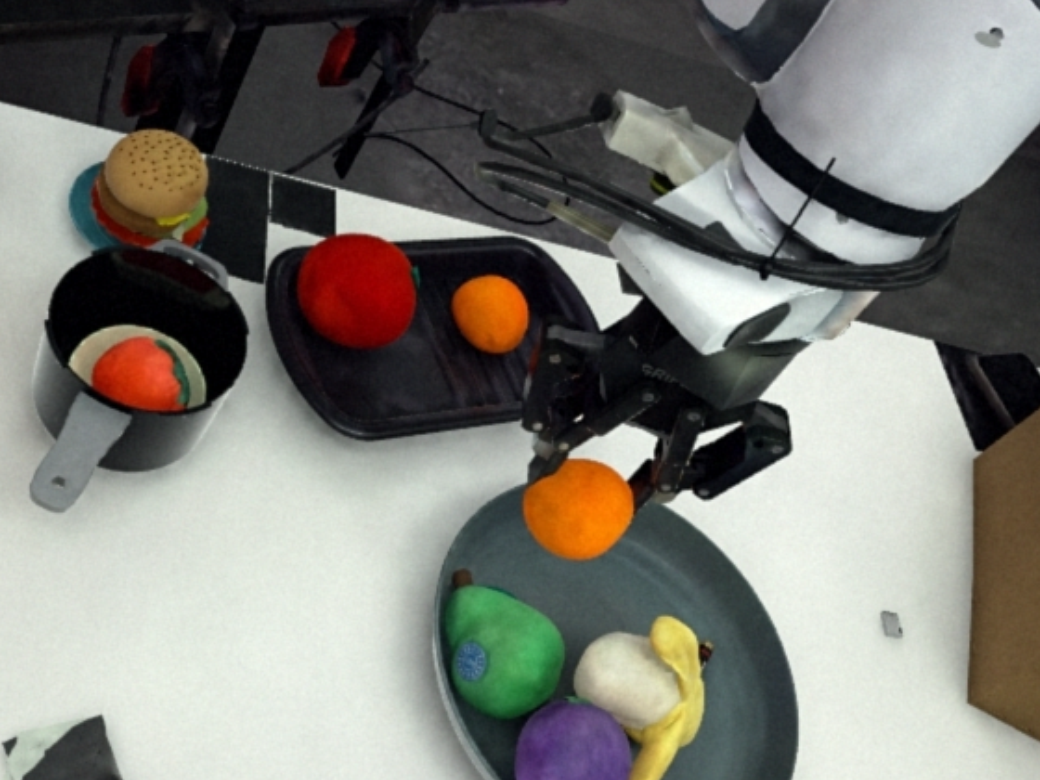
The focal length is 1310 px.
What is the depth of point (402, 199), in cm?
213.3
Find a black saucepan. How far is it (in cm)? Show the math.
Location: (142, 286)
Endpoints: (136, 473), (143, 248)
Size in the image = sqrt((143 - 136)^2 + (473 - 248)^2) = 225 px
Actual size ≈ 13.2 cm
Distance from the camera = focal length * actual size / size in the image = 1310 * 13.2 / 225 = 76.9 cm
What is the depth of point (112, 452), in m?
0.743
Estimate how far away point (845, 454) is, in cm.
103.1
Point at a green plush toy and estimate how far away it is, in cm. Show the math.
Location: (507, 671)
Endpoints: (443, 624), (556, 686)
Size in the image = sqrt((556 - 443)^2 + (686 - 624)^2) = 129 px
Actual size ≈ 7.5 cm
Distance from the camera = focal length * actual size / size in the image = 1310 * 7.5 / 129 = 76.2 cm
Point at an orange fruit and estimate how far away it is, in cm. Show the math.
Location: (572, 528)
Endpoints: (537, 540), (623, 477)
Size in the image = sqrt((623 - 537)^2 + (540 - 477)^2) = 107 px
Actual size ≈ 5.6 cm
Distance from the camera = focal length * actual size / size in the image = 1310 * 5.6 / 107 = 68.6 cm
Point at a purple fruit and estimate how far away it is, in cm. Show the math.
Location: (556, 760)
Endpoints: (516, 756), (629, 775)
Size in the image = sqrt((629 - 516)^2 + (775 - 756)^2) = 115 px
Actual size ≈ 6.3 cm
Distance from the camera = focal length * actual size / size in the image = 1310 * 6.3 / 115 = 71.8 cm
